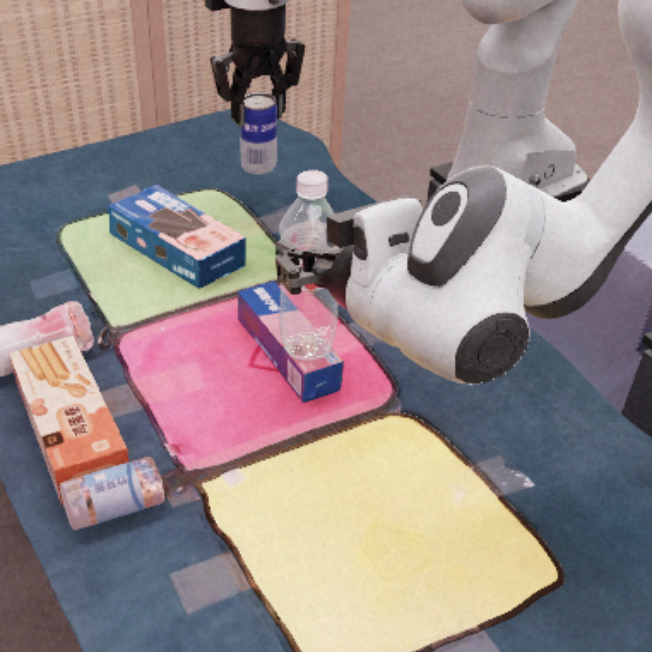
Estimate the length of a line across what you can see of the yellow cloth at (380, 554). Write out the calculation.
Actual span: about 36.4 cm
Endpoints: (212, 527), (563, 584)
Span in pixels = sqrt((563 - 212)^2 + (584 - 527)^2) = 356 px
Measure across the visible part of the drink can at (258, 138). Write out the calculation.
Actual span: about 11.5 cm
Endpoints: (258, 92), (258, 174)
Span in pixels = 174 - 92 = 82 px
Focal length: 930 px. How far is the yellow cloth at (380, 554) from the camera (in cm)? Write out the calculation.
Depth = focal length * actual span / span in pixels = 930 * 36.4 / 356 = 95.1 cm
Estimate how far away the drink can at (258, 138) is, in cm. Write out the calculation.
Depth = focal length * actual span / span in pixels = 930 * 11.5 / 82 = 130.4 cm
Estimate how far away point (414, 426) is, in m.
1.112
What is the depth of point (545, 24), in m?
1.315
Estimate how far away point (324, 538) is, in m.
0.994
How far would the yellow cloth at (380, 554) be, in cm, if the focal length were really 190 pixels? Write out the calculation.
Depth = focal length * actual span / span in pixels = 190 * 36.4 / 356 = 19.4 cm
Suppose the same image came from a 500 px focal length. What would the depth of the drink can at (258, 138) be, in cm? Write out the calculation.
Depth = focal length * actual span / span in pixels = 500 * 11.5 / 82 = 70.1 cm
